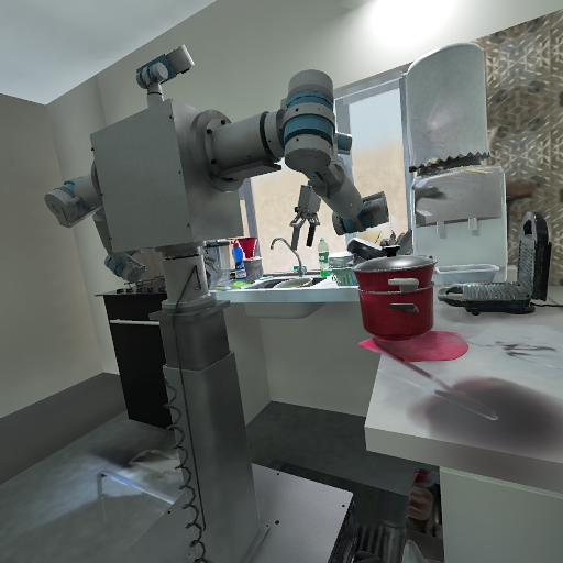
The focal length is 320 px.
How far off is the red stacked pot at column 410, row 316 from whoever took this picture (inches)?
26.1 inches
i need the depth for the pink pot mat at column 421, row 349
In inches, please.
25.1 inches
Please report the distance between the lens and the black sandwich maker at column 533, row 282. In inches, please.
28.3 inches
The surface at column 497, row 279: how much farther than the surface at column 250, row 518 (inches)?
10.1 inches
